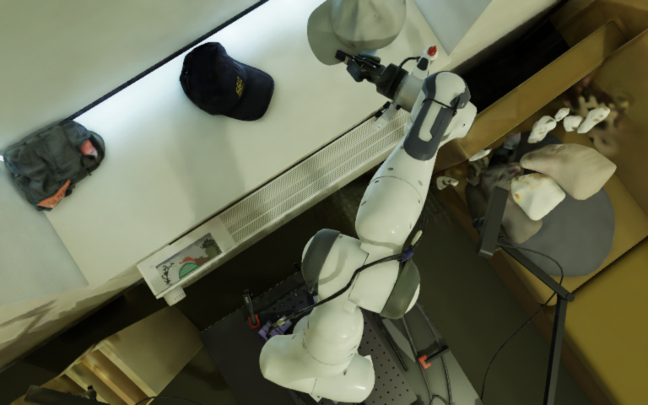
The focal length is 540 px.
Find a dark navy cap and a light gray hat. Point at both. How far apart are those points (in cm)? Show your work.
Dark navy cap: at (218, 94), depth ≈ 150.9 cm
Light gray hat: at (332, 20), depth ≈ 127.6 cm
Difference in the image plane ≈ 33.9 cm
Depth difference = 150.9 − 127.6 = 23.3 cm
Distance = √(difference in the image plane² + depth difference²) = √(33.9² + 23.3²) = 41.1 cm
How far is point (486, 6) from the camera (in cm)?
125.4
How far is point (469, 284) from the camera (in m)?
2.355
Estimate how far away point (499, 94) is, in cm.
240.2
